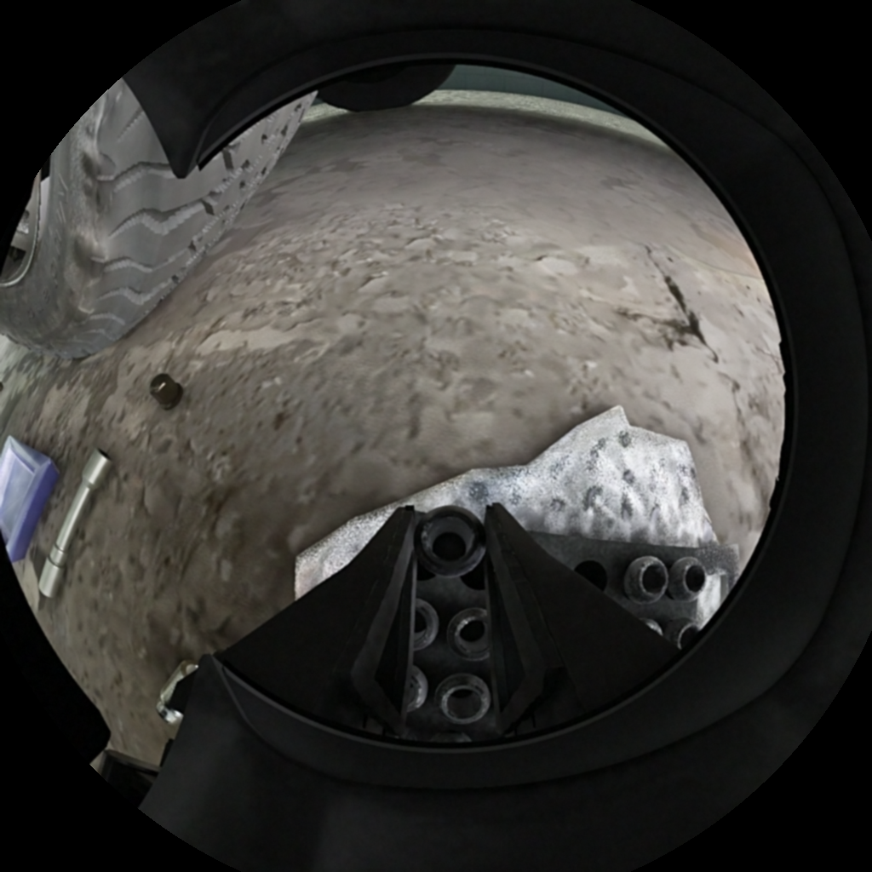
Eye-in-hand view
how much the gripper must go left-right, up-down and front-back for touching the dark lug nut at column 172, row 393? A rough figure will do. Reply in plain English.
The arm brings its fingertips to the dark lug nut at column 172, row 393 by translating the gripper 8 in to the left, 0 in up and 4 in forward.
Robot, how far forward along the approach axis is the silver socket extension bar at column 93, row 468 from your fingertips? A rough figure will do. Reply in plain English.
Depth-wise, along the approach, the silver socket extension bar at column 93, row 468 lies in front of the fingers by 2 in.
What lateral offset do the fingertips have to make up to be aligned with the silver socket extension bar at column 93, row 468? A rough figure will do. Reply in plain English.
Taken left-right from the claw, the silver socket extension bar at column 93, row 468 is located 11 in to the left.
